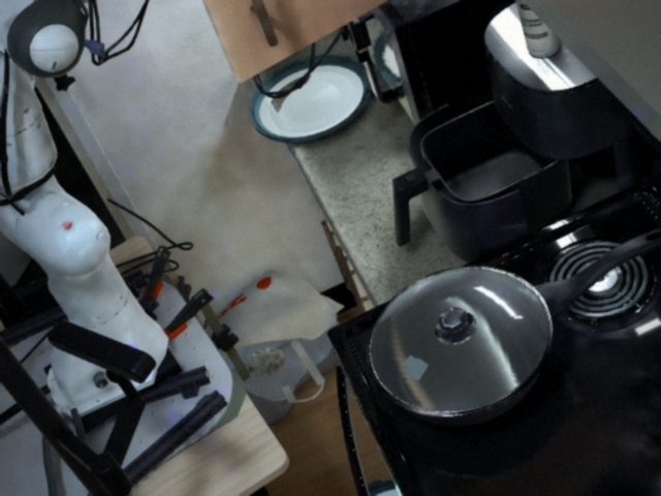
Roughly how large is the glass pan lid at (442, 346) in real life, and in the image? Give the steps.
Actual size ≈ 27.1 cm
Edge pixels: (369, 371), (549, 311)
Size in pixels = √((549 - 369)² + (371 - 311)²) = 190 px
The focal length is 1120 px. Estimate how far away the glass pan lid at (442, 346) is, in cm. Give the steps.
Depth = focal length × actual size / size in pixels = 1120 × 27.1 / 190 = 159.7 cm
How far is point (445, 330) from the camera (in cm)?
157.4
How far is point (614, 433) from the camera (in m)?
1.529
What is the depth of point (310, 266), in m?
2.909
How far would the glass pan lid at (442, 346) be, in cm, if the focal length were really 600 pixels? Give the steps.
Depth = focal length × actual size / size in pixels = 600 × 27.1 / 190 = 85.6 cm
